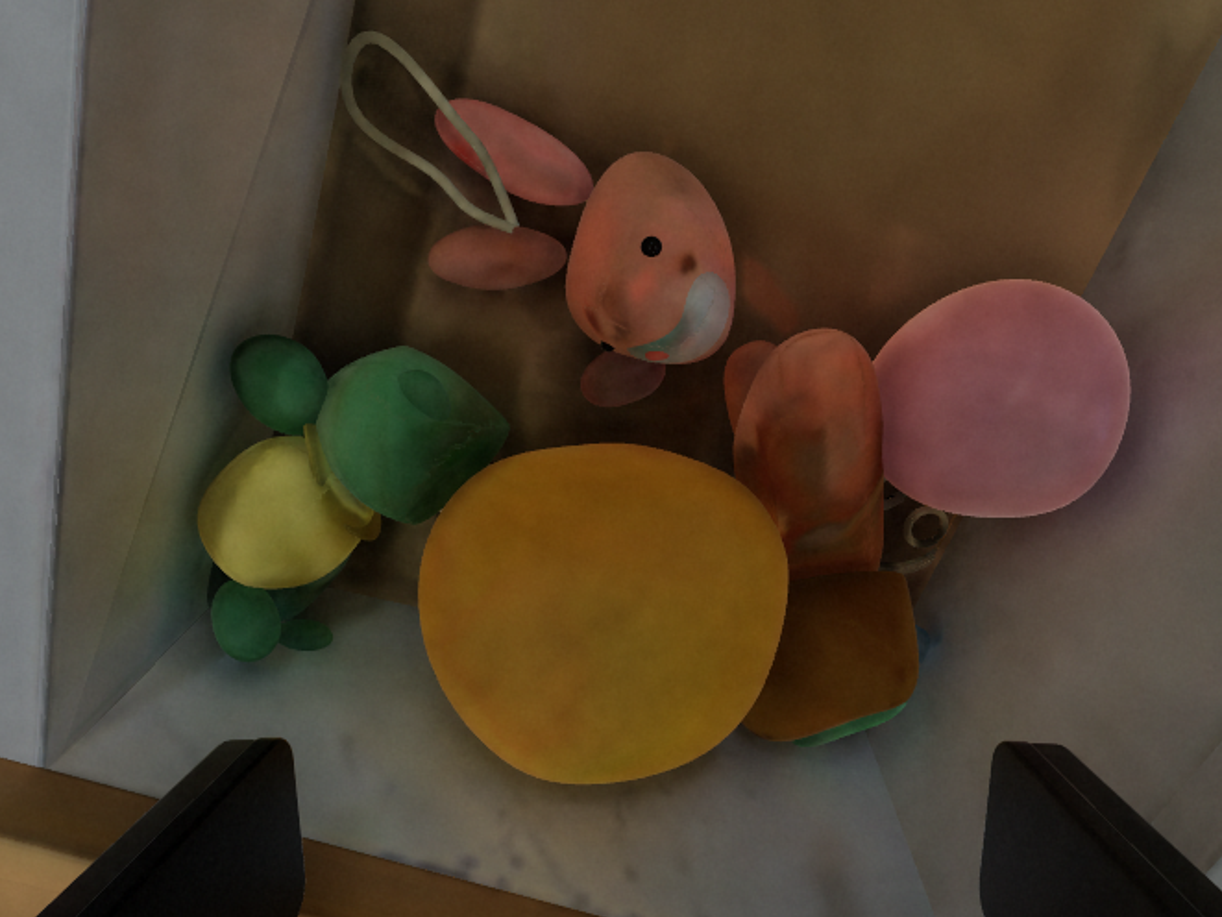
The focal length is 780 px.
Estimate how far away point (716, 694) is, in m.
0.119
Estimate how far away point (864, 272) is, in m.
0.161
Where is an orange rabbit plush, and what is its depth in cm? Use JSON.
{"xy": [653, 206], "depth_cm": 12.1}
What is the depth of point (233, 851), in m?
0.073
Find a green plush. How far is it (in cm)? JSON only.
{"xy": [394, 426], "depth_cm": 12.3}
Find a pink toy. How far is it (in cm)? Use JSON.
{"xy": [997, 398], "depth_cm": 12.5}
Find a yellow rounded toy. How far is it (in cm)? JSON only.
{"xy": [524, 583], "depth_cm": 11.5}
